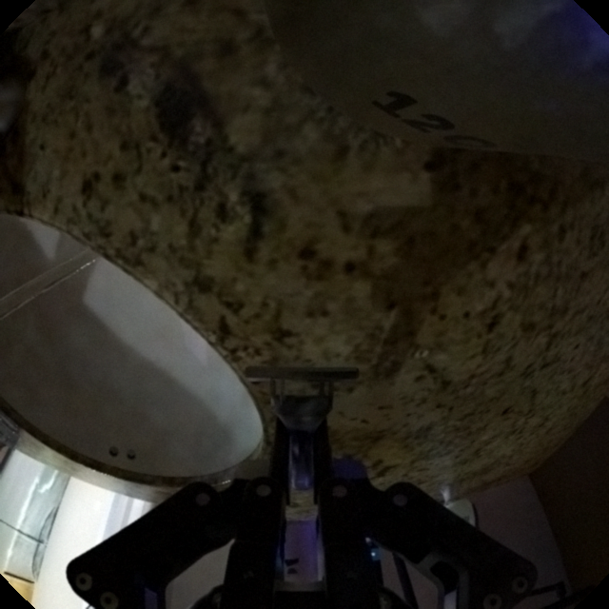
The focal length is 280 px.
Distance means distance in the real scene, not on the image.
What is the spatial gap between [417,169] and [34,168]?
7.34 inches

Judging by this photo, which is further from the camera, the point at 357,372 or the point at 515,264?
the point at 515,264

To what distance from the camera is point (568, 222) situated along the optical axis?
4.27 inches

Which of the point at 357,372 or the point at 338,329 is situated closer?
the point at 357,372

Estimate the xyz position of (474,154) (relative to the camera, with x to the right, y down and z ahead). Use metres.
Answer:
(0.074, -0.066, 0.095)

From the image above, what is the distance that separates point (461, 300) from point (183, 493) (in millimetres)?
152

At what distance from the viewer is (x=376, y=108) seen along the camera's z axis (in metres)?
0.04

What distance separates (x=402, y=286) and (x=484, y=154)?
7.6cm

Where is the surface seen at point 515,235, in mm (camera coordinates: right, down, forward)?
(110, -36, 115)

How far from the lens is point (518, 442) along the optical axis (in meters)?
0.25

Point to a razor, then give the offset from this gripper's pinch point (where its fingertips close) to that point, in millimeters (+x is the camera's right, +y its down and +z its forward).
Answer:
(305,417), offset (2, -14, -24)

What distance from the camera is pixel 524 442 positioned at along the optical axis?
0.851ft

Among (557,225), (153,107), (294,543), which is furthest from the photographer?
(294,543)

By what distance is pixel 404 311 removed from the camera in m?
0.14

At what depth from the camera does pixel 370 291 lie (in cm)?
13.0

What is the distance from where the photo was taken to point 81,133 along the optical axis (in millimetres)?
80

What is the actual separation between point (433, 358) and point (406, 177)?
107 mm

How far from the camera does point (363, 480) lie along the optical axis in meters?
0.08
